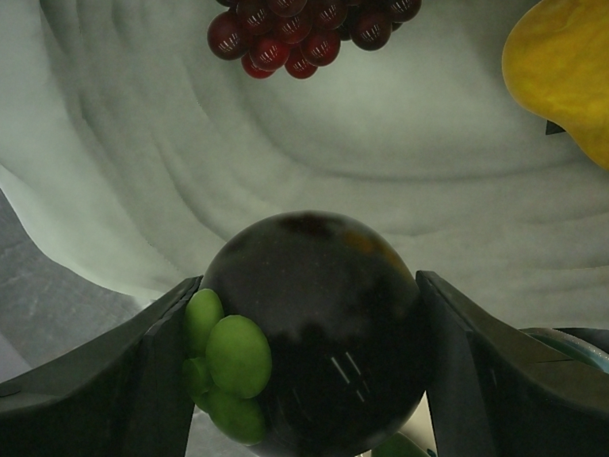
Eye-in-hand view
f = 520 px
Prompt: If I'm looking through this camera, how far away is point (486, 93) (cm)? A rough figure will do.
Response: It's about 28 cm away.

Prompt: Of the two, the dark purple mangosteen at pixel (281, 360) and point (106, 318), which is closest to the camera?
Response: I'd say the dark purple mangosteen at pixel (281, 360).

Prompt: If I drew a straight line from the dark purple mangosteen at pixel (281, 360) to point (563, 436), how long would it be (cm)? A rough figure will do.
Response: approx 5 cm

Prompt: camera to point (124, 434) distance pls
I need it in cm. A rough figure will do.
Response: Point (124, 434) sits about 9 cm away.

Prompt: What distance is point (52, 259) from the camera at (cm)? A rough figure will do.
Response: Looks like 21 cm.

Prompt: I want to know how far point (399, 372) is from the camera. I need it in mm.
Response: That's 113 mm.

